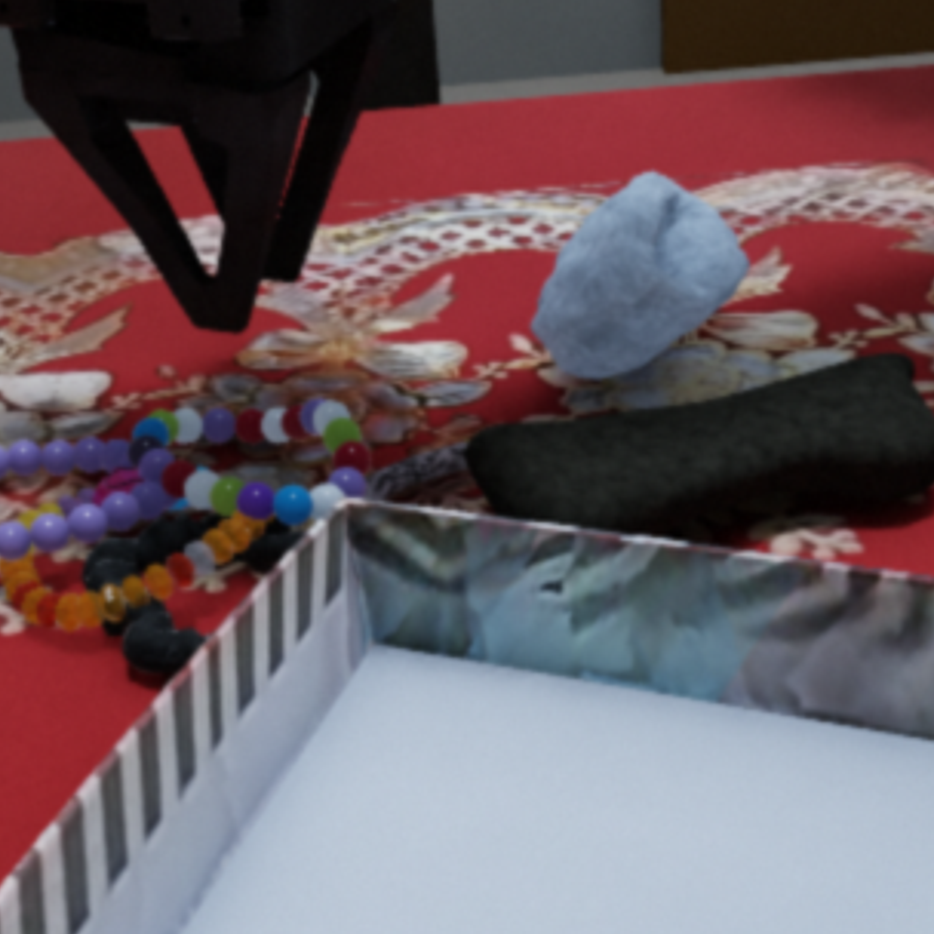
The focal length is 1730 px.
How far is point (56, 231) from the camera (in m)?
0.625
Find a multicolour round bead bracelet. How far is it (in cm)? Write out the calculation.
Location: (268, 425)
Edges: (138, 472), (371, 458)
Size in pixels = √((371 − 138)² + (472 − 458)²) = 233 px
Real size ≈ 6.1 cm
Distance = focal length × real size ÷ size in pixels = 1730 × 6.1 ÷ 233 = 45.3 cm
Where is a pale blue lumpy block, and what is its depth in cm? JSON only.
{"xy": [625, 317], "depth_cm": 46.3}
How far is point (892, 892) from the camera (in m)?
0.319
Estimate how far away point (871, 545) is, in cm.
42.1
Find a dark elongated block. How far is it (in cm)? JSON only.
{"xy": [692, 447], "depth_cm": 42.4}
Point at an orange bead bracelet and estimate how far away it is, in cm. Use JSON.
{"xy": [13, 579], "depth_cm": 41.6}
